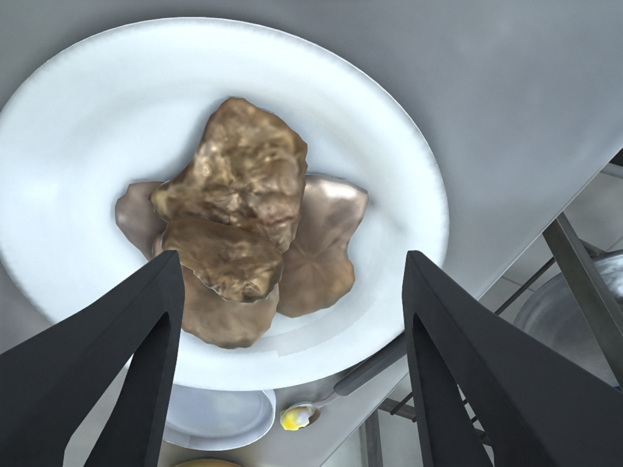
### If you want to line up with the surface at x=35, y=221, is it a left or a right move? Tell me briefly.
Pretty sure it's left.

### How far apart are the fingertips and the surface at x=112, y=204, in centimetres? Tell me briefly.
About 19.1 centimeters.

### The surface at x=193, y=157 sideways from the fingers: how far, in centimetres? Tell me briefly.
Just about 5.1 centimeters left.

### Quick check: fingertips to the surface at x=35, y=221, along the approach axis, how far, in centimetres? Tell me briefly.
Roughly 12.8 centimeters ahead of the tips.

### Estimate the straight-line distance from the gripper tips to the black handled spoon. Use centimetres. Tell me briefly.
About 29.4 centimeters from the black handled spoon.

